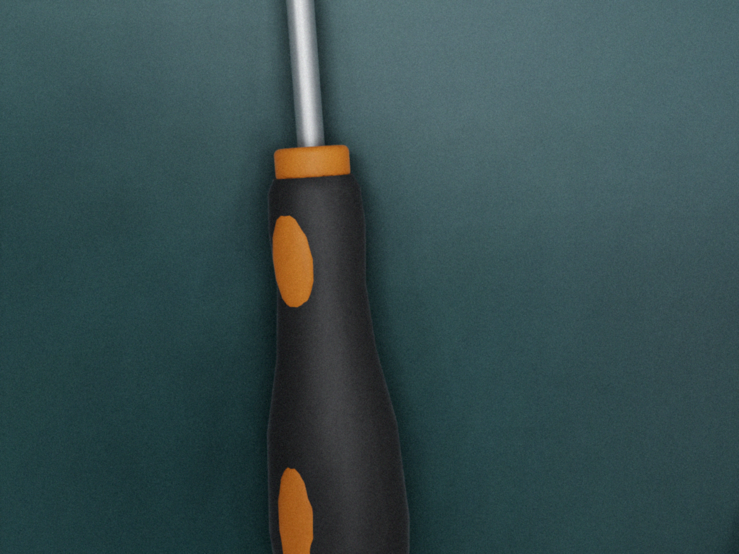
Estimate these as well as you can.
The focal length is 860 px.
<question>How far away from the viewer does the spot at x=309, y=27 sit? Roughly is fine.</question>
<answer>About 13 centimetres.</answer>
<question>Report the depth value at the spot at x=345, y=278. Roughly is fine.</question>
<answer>The camera is 13 centimetres from the spot at x=345, y=278.</answer>
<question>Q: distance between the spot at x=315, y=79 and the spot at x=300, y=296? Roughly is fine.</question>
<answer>It comes to 3 centimetres.</answer>
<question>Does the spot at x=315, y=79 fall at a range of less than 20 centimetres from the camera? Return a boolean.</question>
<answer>true</answer>
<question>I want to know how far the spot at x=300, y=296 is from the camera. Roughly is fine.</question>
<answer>I'd estimate 13 centimetres.</answer>
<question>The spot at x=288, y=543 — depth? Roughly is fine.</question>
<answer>The camera is 13 centimetres from the spot at x=288, y=543.</answer>
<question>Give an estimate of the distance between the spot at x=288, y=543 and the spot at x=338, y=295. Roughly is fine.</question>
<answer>My estimate is 4 centimetres.</answer>
